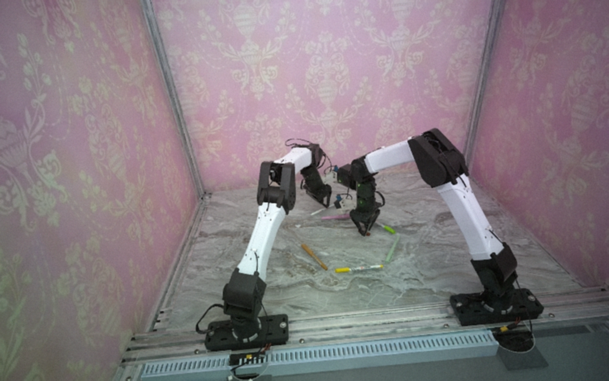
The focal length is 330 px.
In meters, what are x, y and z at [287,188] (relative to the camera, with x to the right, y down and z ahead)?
(-0.045, -0.005, 0.868)

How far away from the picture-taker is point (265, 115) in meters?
1.349

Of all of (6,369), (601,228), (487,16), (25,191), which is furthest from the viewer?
(487,16)

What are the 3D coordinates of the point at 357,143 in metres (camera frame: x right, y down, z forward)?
(0.227, -0.203, 1.429)

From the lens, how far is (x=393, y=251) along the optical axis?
1033 mm

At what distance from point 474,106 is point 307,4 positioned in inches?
30.38

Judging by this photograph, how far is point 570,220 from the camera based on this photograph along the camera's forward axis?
3.162ft

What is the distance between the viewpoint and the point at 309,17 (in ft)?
3.863

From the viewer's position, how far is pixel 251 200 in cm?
137.9

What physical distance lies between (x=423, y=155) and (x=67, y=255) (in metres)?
0.784

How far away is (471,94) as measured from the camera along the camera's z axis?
4.406 ft

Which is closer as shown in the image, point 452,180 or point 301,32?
point 452,180

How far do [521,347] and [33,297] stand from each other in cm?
100.5

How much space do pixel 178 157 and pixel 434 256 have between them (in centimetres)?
100.6

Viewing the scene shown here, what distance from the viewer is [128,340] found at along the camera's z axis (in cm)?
84.2

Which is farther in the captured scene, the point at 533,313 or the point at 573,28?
the point at 573,28

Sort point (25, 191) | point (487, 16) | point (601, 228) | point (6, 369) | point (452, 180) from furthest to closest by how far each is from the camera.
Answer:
point (487, 16), point (601, 228), point (452, 180), point (25, 191), point (6, 369)

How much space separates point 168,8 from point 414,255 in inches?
45.60

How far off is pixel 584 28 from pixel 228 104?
3.686ft

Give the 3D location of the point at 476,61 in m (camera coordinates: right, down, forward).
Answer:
(0.663, -0.495, 1.278)

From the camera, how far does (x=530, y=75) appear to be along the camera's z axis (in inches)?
41.83

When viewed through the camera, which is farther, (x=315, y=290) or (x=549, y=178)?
(x=549, y=178)

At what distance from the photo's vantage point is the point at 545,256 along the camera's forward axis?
3.191ft
